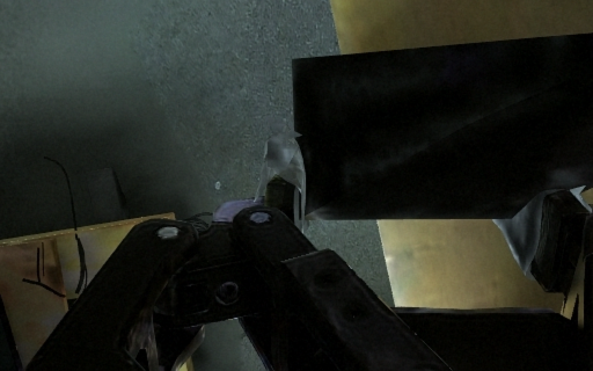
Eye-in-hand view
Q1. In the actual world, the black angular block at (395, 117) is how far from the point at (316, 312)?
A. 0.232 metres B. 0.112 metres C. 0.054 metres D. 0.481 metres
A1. C.

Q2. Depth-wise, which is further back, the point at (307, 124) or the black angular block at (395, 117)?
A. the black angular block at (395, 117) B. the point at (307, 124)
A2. B.

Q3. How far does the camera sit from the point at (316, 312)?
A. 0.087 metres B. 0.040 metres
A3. A.

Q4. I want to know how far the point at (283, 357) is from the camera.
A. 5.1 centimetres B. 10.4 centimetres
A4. B.

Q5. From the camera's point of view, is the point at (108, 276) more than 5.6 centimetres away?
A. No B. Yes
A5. B.

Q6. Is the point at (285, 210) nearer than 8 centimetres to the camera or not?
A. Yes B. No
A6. B.

